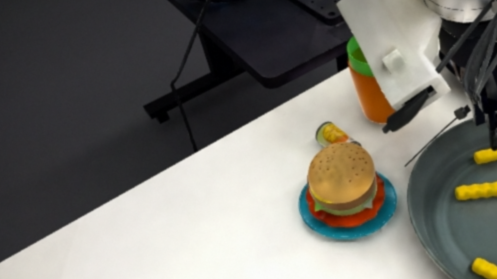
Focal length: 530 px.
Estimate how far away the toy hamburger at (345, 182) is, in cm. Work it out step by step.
Actual size ≈ 8.4 cm
Edge pixels: (345, 142), (345, 227)
Size in pixels = 227 − 142 = 85 px
Distance from the camera = focal length × actual size ÷ size in pixels = 530 × 8.4 ÷ 85 = 52.4 cm
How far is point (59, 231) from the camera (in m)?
0.590
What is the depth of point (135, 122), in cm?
194.0
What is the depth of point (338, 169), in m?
0.501
